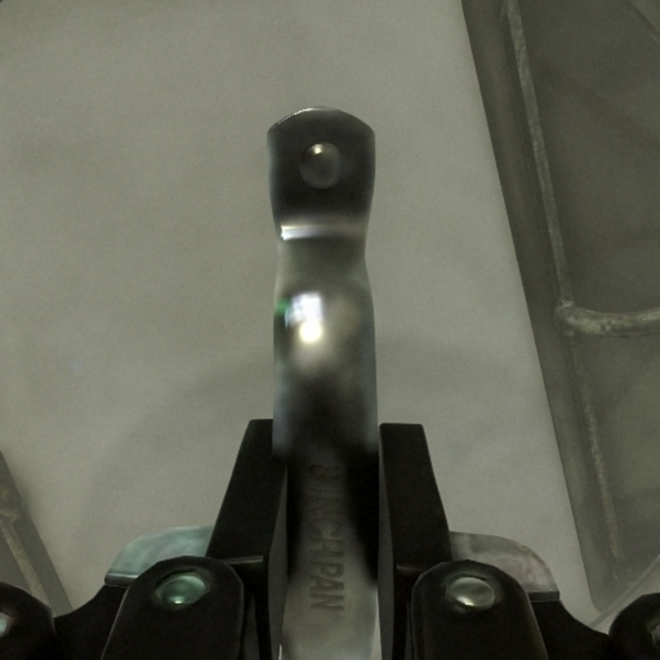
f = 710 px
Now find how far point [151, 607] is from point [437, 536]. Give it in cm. 3.4 centimeters
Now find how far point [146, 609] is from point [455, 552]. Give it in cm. 3.7 centimeters
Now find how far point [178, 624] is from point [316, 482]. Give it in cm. 3.7 centimeters
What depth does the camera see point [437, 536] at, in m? 0.085 meters
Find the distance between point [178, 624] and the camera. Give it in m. 0.066 meters
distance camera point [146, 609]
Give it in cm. 6.8 centimeters
